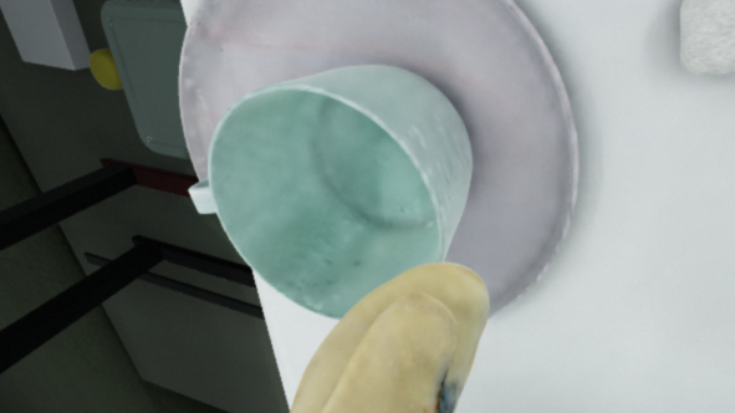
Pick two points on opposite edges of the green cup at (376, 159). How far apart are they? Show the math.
Physical size ≈ 14.2 cm
Endpoints: (231, 241), (458, 113)
Size in the image = √((458 − 231)² + (241 − 113)²) = 261 px
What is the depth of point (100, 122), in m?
1.251
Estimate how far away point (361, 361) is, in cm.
9.2
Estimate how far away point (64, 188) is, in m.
1.136
